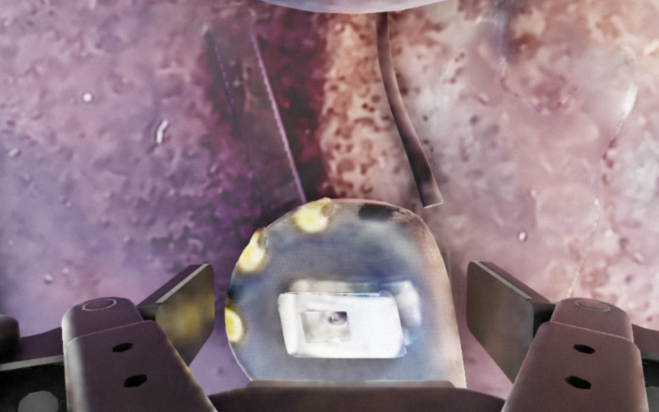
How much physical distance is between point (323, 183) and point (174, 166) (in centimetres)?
5.5

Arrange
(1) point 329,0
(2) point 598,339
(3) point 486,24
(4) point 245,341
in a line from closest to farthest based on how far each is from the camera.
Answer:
1. (2) point 598,339
2. (1) point 329,0
3. (4) point 245,341
4. (3) point 486,24

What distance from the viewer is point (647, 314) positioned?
0.136 m

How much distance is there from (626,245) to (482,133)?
0.220 ft

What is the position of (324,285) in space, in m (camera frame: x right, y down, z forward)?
(-0.001, 0.022, 0.104)

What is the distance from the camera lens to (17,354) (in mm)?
66

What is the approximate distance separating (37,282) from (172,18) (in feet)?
0.362

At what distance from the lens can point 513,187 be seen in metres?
0.133

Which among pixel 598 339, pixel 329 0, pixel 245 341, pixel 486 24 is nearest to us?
pixel 598 339

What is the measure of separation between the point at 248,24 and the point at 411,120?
0.224 feet

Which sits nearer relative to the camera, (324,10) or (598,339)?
(598,339)

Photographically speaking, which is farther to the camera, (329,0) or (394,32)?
(394,32)

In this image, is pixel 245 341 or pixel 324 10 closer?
pixel 324 10

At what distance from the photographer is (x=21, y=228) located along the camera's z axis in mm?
138

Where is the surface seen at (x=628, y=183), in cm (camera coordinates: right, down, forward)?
(10.8, -0.8, 13.2)

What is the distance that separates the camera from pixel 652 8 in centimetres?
12.6

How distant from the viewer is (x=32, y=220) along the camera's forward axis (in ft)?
0.452

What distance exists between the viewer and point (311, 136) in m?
0.133

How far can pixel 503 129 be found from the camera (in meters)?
0.131

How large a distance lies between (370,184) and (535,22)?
8.1 centimetres

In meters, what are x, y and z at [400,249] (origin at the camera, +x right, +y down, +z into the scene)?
(0.020, 0.012, 0.103)

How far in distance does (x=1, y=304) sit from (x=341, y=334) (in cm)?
13.2

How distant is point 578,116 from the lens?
130 mm
